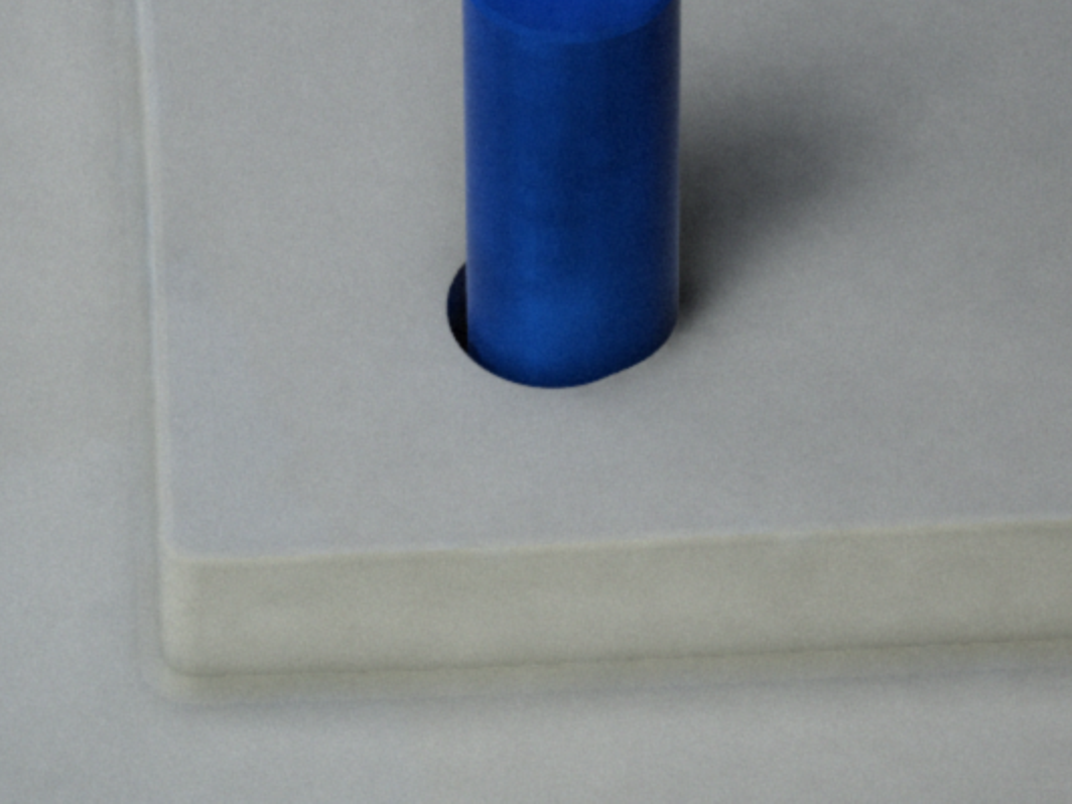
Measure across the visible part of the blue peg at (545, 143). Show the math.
Real size ≈ 1.6 cm
Opposite edges: (463, 143), (678, 143)
Size in pixels = 678 - 463 = 215 px
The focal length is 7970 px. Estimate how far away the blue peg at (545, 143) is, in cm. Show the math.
Depth = focal length * real size / size in pixels = 7970 * 1.6 / 215 = 59.3 cm
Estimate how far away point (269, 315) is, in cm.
60.4
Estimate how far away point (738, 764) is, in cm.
58.9
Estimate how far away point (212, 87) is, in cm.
62.2
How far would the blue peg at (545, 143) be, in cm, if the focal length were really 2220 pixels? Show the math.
Depth = focal length * real size / size in pixels = 2220 * 1.6 / 215 = 16.5 cm
